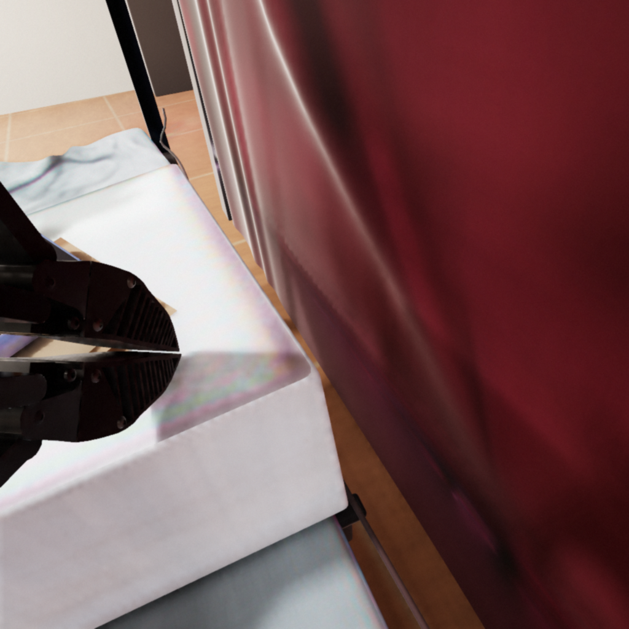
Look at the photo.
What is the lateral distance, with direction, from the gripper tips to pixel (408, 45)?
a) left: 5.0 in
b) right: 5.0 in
b
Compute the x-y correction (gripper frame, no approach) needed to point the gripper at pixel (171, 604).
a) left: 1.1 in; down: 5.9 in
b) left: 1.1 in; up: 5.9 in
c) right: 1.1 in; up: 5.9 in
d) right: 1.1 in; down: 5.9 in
a
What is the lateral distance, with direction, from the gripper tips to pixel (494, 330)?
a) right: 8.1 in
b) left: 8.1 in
a
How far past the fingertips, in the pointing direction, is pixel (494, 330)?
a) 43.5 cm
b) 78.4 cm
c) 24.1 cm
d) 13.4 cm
c
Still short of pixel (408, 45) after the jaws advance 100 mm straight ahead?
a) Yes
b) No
a
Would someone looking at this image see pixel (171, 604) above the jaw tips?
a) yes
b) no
b
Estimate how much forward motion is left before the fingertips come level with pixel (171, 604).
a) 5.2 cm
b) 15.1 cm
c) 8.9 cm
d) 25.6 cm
c
